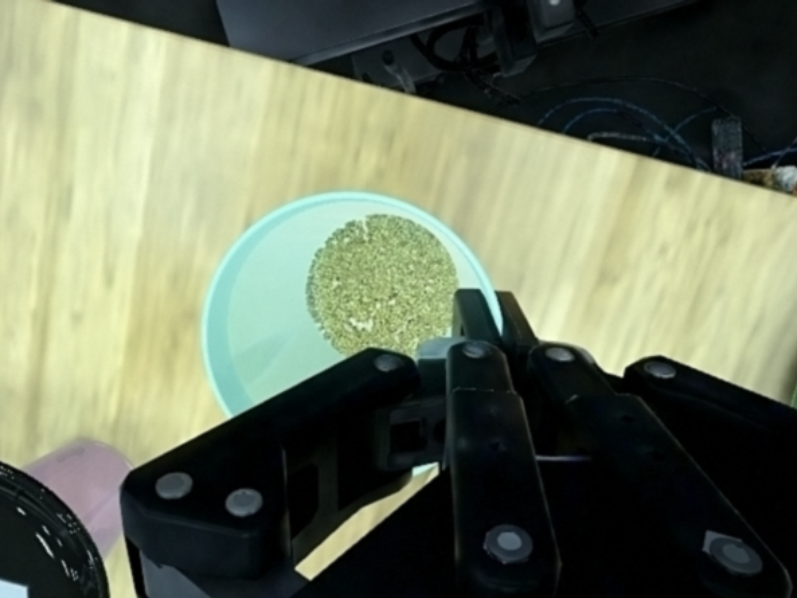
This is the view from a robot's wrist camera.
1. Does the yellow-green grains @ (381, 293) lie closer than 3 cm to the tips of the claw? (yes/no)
no
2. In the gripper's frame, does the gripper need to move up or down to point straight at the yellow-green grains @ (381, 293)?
down
